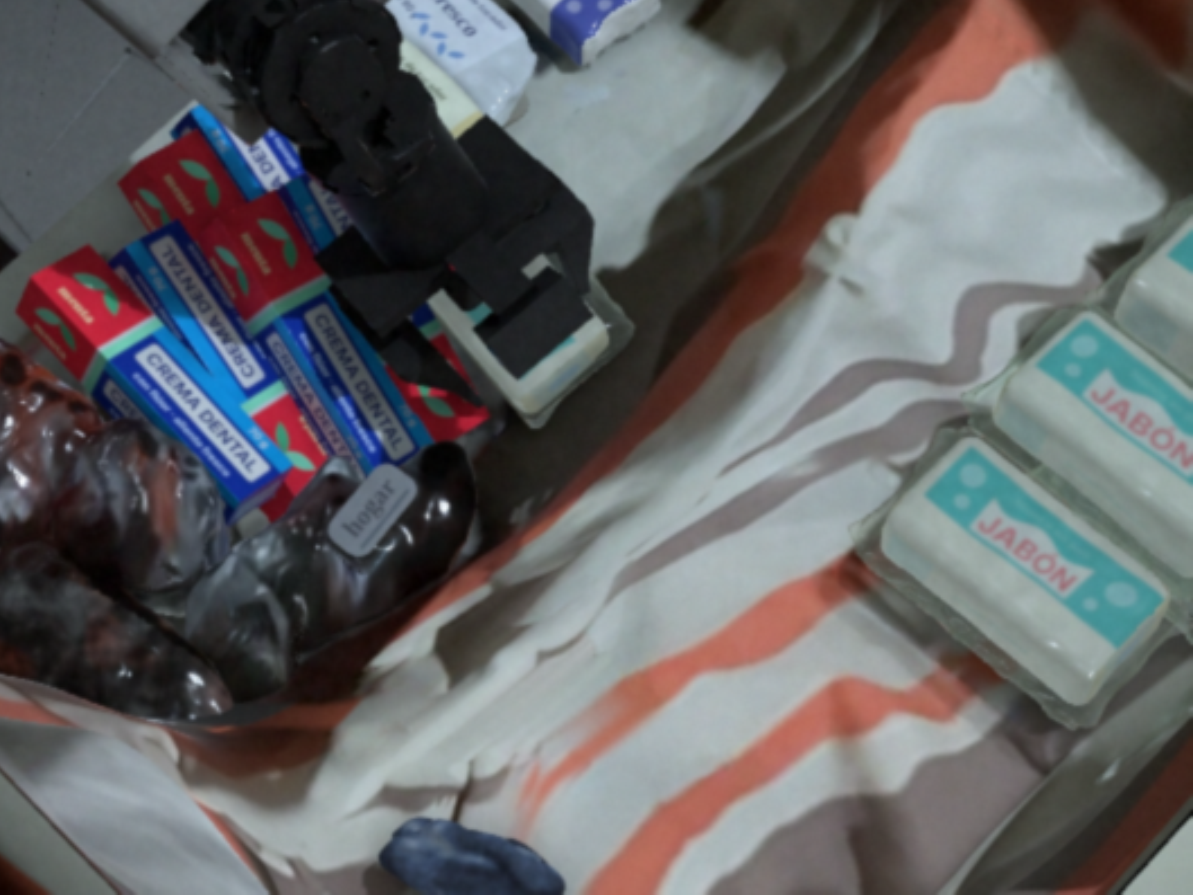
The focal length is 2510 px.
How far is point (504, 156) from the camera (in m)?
1.11
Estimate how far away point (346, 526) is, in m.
1.10
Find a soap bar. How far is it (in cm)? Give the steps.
Location: (1085, 379)
Opposite edges: (1069, 507), (1182, 372)
Apparent size = sqrt((1182 - 1069)^2 + (507 - 372)^2) = 176 px
True size: about 7.0 cm
Depth = focal length * true size / apparent size = 2510 * 7.0 / 176 = 99.8 cm
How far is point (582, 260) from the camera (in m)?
1.13
